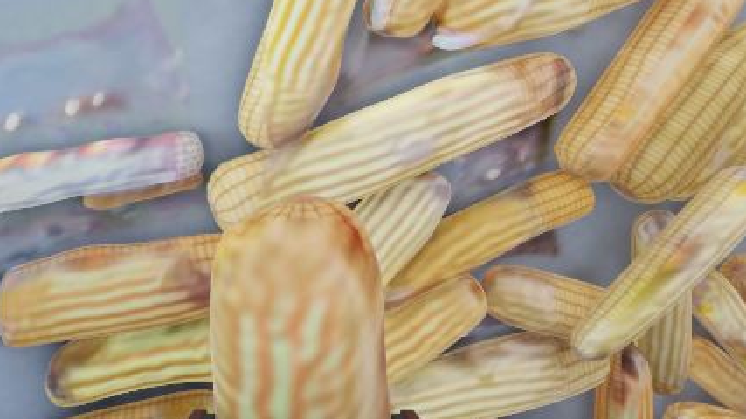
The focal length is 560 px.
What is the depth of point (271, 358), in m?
0.150
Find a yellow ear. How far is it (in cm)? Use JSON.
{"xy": [269, 96], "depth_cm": 29.6}
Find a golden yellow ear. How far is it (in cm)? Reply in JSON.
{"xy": [537, 210], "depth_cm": 37.8}
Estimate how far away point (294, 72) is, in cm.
29.3
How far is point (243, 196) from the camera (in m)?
0.302
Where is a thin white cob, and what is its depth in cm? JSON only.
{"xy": [51, 170], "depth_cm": 28.4}
